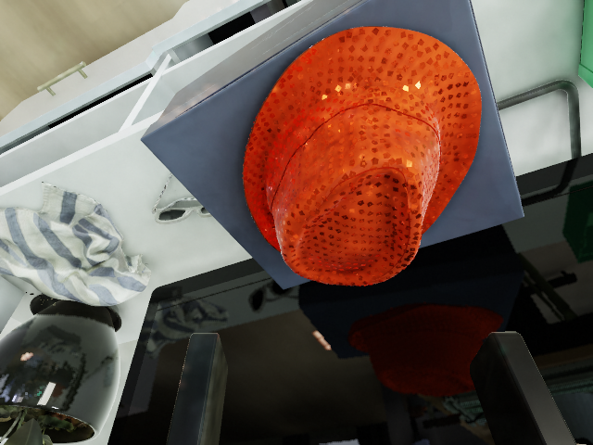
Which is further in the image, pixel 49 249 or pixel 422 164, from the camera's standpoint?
pixel 49 249

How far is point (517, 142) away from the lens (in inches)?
19.89

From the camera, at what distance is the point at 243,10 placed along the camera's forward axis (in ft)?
1.964

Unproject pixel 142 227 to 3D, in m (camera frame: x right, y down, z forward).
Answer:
(-0.260, 0.009, 0.623)

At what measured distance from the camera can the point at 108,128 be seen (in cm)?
71.9

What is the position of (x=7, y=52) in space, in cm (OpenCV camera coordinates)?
(-78.5, -46.3, 100.4)

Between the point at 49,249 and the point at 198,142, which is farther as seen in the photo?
the point at 49,249

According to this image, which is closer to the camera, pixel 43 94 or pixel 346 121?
pixel 346 121

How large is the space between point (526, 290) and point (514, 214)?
86 millimetres

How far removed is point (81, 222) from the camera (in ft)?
1.954

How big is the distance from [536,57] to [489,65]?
0.051m

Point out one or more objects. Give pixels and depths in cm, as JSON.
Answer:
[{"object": "white sunglasses", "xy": [170, 214], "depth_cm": 56.7}, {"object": "striped cloth", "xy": [83, 251], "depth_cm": 62.2}, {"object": "orange hat", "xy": [397, 133], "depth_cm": 27.0}, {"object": "dark blue box", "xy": [224, 77], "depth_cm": 35.3}]

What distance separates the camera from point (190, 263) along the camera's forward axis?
27.22 inches

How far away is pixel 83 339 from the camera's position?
2.188ft

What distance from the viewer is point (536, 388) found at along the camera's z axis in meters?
0.086

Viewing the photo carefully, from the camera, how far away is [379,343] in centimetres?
43.9

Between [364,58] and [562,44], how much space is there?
0.932 ft

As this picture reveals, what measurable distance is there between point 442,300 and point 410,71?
0.272m
